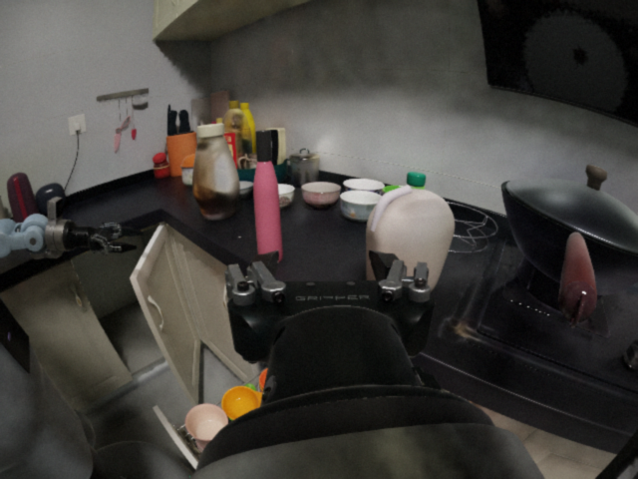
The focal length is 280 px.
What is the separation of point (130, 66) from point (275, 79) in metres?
0.741

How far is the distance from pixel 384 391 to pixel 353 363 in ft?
0.072

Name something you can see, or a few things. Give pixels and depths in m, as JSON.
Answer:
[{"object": "wok", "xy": [578, 253], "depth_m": 0.186}, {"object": "bottle", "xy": [217, 159], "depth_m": 0.650}, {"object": "lidded cylindrical container", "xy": [301, 174], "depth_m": 0.968}, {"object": "cream cabinet door", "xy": [172, 340], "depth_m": 0.778}]

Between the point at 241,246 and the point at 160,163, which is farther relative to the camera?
the point at 160,163

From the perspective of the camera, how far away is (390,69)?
28.52 inches

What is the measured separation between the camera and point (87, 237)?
0.482 m

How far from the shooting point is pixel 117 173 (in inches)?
43.11

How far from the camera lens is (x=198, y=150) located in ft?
2.108

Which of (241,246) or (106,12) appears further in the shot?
(106,12)

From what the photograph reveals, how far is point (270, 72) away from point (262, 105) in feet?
0.508

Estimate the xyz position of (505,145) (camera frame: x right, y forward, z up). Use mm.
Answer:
(489, 596, 246)

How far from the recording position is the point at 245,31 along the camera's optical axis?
1.030 metres

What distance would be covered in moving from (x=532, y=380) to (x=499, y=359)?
0.191 feet

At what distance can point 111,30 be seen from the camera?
79.0 cm

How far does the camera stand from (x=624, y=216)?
24.3 cm

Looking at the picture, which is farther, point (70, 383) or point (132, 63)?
point (132, 63)

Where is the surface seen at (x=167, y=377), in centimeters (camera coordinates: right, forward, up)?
(-69.0, 105.2, -63.1)

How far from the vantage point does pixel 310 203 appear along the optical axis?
765 millimetres
